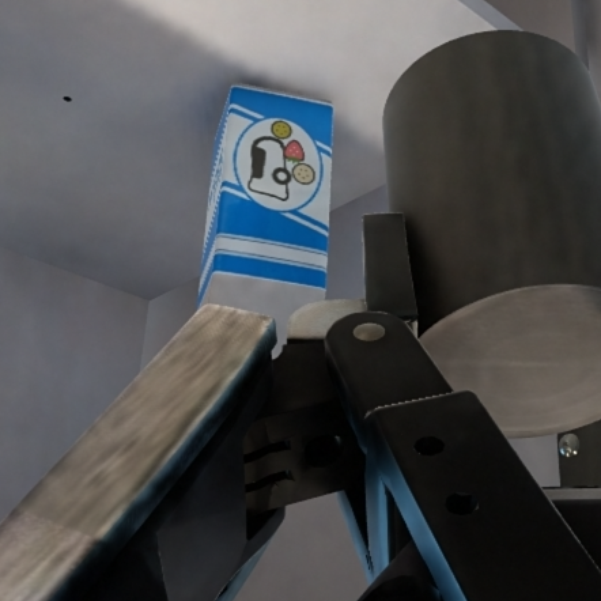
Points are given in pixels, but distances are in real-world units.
Between the point at <592, 223> and the point at <294, 193>, how far is it? Answer in a sentence.
Measured in 3D, the distance from the point at <294, 193> to the point at <592, 223> is 191 mm.
Between the point at <208, 438> and the point at <503, 269>, how far is it? Answer in a sentence.
Measured in 3D, the distance from the point at <503, 269> to the point at <208, 438> is 56 mm.
Between the point at <369, 95> and the point at <438, 371>, how far is it? Answer in a sentence.
Measured in 3D, the distance from the point at <438, 371> to the point at <369, 95> is 247 mm.
